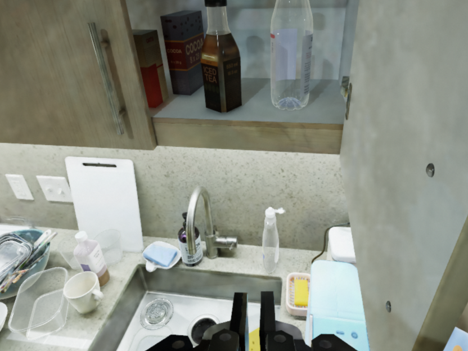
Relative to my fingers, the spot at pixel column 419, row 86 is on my right.
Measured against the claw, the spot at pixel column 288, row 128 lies right.
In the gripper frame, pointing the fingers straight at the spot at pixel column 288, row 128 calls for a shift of 5.5 centimetres to the right and 11.8 centimetres up.
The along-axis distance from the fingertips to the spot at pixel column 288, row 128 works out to 42.0 centimetres.
